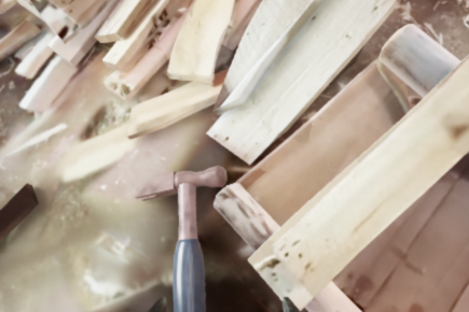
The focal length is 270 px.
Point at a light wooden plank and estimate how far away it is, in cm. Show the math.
Location: (375, 204)
Edge pixels: (374, 143), (422, 194)
Apparent span = sqrt((422 - 374)^2 + (194 - 143)^2) = 70 px
Physical span ≈ 5.8 cm
Depth = focal length * physical span / apparent span = 270 * 5.8 / 70 = 22.4 cm
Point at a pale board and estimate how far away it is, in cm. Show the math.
Location: (294, 75)
Edge pixels: (283, 50), (325, 87)
Apparent span = sqrt((325 - 283)^2 + (87 - 50)^2) = 56 px
Physical span ≈ 6.8 cm
Depth = focal length * physical span / apparent span = 270 * 6.8 / 56 = 32.8 cm
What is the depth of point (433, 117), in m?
0.247
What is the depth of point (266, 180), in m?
0.301
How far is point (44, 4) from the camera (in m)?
0.397
